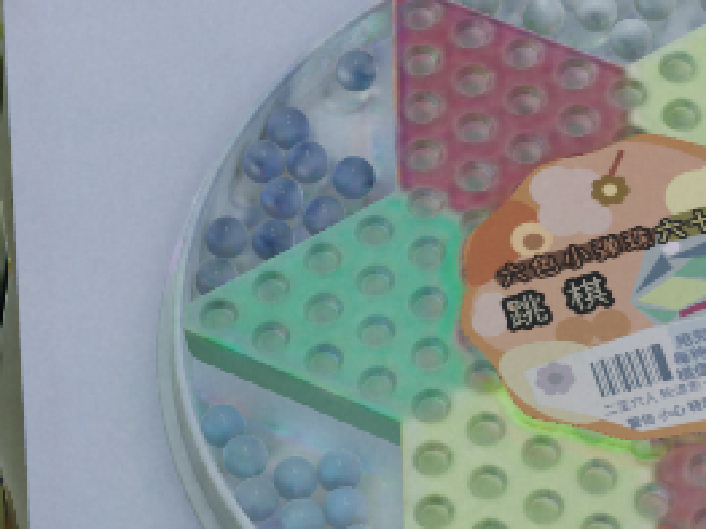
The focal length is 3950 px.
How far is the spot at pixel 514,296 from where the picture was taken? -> roughly 113.9 cm
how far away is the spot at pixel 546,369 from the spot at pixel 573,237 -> roughly 4.6 cm
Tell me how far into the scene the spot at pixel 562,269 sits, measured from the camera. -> roughly 114.3 cm
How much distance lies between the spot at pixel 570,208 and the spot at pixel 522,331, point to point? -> roughly 4.5 cm
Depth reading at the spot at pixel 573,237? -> roughly 114.9 cm
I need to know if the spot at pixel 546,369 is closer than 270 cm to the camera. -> yes
